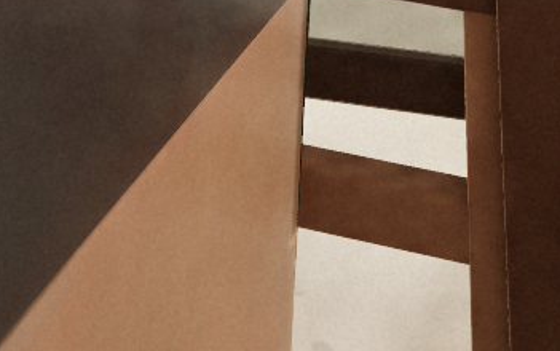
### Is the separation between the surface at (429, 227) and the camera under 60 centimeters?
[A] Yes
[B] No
B

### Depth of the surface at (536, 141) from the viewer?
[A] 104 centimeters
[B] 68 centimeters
A

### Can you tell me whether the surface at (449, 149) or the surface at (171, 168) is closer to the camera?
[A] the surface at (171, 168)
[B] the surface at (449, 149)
A

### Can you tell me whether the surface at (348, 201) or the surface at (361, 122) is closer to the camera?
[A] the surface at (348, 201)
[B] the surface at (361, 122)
A

